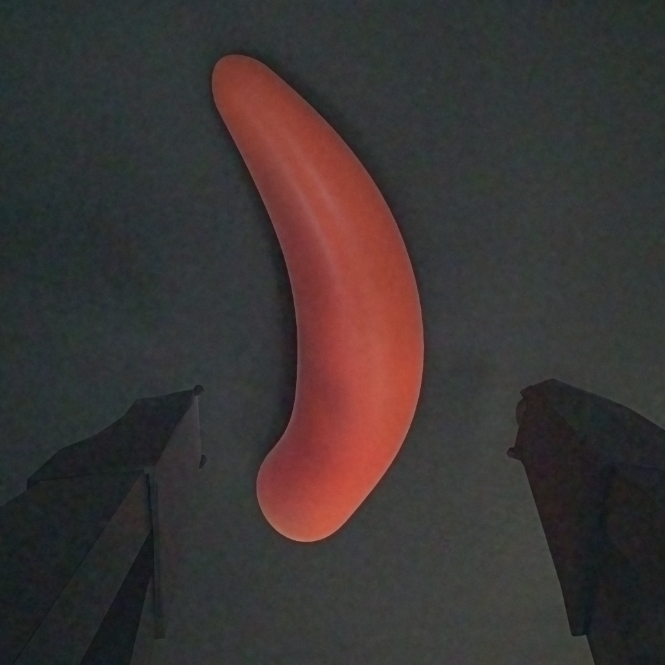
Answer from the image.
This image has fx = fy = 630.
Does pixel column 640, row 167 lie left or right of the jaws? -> right
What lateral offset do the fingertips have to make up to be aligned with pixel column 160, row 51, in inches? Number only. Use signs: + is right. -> -1
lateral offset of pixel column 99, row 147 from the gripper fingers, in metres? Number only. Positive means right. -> -0.04
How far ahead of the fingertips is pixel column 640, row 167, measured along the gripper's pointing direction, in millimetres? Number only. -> 17
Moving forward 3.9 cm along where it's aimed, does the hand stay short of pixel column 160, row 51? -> No.
